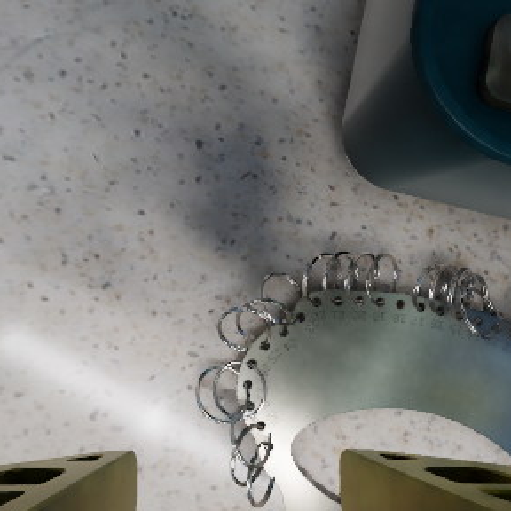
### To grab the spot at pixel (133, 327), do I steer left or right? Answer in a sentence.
From the hand's current position, the spot at pixel (133, 327) is to the left.

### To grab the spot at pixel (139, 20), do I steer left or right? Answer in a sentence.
From the hand's current position, the spot at pixel (139, 20) is to the left.

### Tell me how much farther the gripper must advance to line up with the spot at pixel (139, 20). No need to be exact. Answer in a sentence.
Depth-wise, along the approach, the spot at pixel (139, 20) lies in front of the fingers by 0.06 m.

